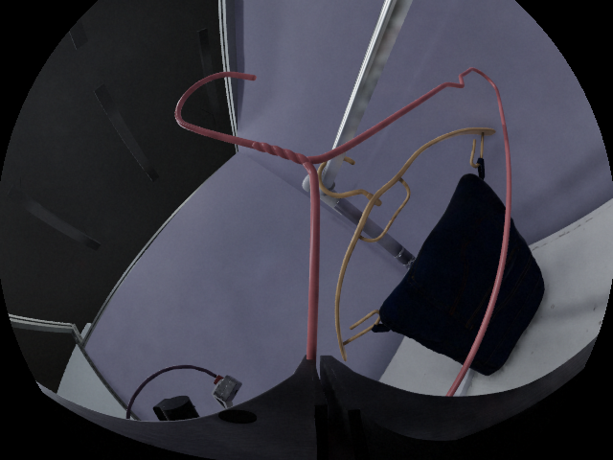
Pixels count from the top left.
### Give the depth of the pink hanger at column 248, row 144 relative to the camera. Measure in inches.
3.8 inches.

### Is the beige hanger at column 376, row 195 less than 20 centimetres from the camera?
Nope.

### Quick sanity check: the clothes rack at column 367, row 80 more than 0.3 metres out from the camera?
Nope.

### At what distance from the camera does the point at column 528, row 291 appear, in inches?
7.9 inches.

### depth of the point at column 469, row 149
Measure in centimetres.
30.5 centimetres.

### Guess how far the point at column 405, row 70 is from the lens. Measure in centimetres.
27.4 centimetres.

